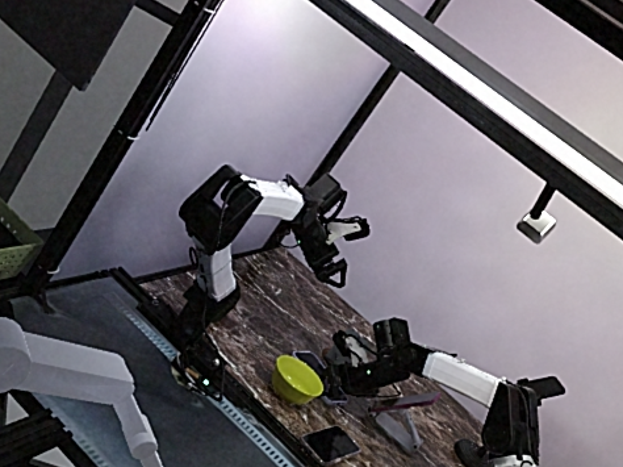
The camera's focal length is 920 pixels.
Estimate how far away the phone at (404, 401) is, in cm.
203.7
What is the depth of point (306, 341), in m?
2.162
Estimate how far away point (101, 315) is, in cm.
175.7
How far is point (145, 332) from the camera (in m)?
1.792
